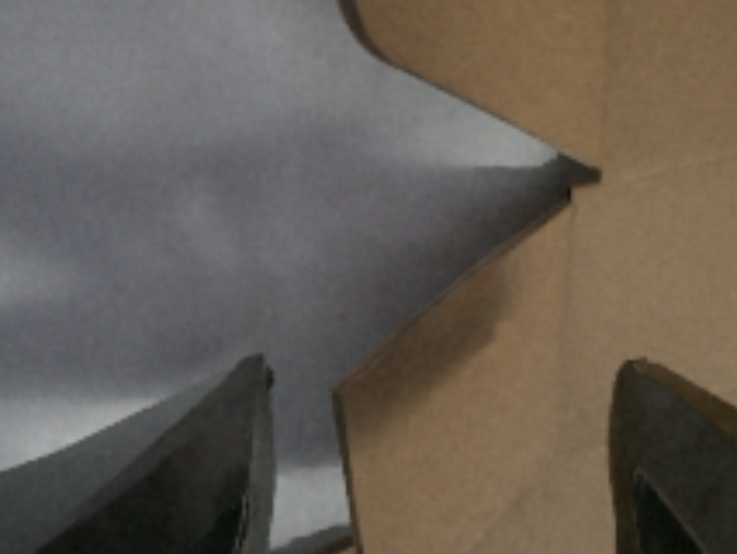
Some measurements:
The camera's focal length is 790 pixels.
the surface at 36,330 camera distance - 0.094 meters
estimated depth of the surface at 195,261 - 0.097 meters
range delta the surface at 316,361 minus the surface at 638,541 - 0.032 meters
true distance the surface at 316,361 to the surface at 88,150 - 0.039 meters
